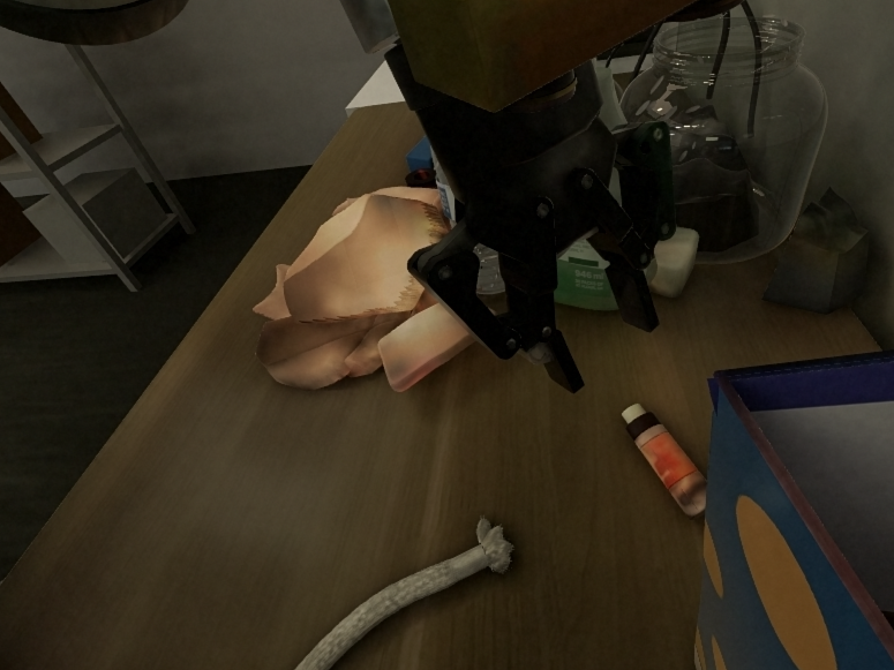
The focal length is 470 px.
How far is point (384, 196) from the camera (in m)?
0.421
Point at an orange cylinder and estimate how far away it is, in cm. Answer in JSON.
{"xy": [644, 427], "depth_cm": 31.4}
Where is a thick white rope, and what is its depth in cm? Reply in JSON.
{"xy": [357, 624], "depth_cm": 25.4}
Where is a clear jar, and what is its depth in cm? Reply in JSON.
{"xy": [716, 78], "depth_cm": 36.8}
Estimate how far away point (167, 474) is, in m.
0.361
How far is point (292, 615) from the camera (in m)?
0.273
